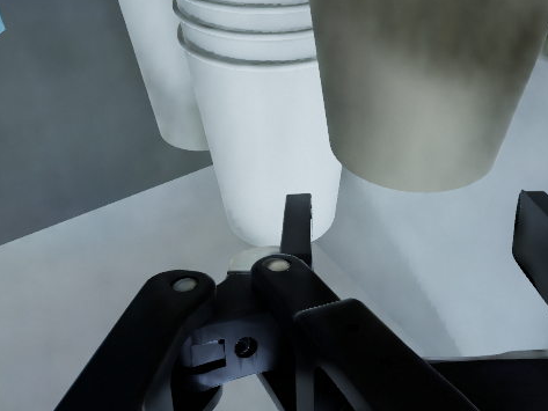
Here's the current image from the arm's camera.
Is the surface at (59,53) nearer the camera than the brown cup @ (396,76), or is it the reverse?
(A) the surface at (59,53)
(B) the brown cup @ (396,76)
(B)

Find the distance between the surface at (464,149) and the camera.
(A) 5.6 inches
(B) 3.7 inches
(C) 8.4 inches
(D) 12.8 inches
(A)

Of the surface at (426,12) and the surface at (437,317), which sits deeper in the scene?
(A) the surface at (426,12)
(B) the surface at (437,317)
(B)

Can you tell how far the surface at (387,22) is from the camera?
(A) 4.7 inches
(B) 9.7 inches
(A)

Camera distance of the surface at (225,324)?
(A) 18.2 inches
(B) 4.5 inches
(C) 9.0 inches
(B)

